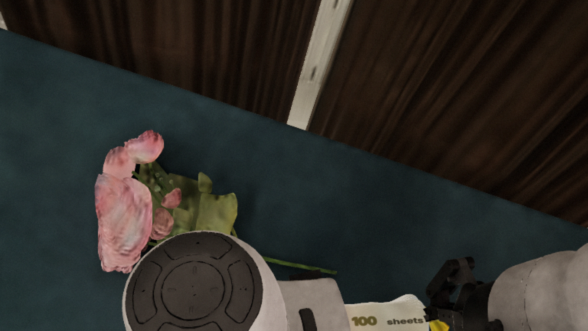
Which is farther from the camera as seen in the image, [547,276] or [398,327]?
[398,327]

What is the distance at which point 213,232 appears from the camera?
14.13 inches

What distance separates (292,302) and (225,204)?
275 millimetres

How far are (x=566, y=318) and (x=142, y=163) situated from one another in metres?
0.48

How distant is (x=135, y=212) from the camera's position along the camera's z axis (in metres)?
0.65

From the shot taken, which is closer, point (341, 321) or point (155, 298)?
point (155, 298)

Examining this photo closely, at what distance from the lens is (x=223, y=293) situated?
0.33m

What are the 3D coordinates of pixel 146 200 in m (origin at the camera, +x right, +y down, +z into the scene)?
(-0.147, 0.035, 0.661)

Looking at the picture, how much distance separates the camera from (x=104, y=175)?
2.281ft

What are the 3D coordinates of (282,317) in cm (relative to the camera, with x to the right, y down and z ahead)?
(-0.6, 8.6, 37.4)

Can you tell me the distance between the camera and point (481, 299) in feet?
1.77

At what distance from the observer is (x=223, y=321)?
0.32m

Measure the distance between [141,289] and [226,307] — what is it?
4.4 centimetres

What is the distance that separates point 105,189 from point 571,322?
44.4cm

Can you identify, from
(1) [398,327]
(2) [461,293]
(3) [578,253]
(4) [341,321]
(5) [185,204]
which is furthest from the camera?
(5) [185,204]

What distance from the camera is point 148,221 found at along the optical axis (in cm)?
66.4

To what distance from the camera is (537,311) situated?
1.512 ft

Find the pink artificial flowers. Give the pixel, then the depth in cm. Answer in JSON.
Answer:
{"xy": [136, 217], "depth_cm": 64.8}
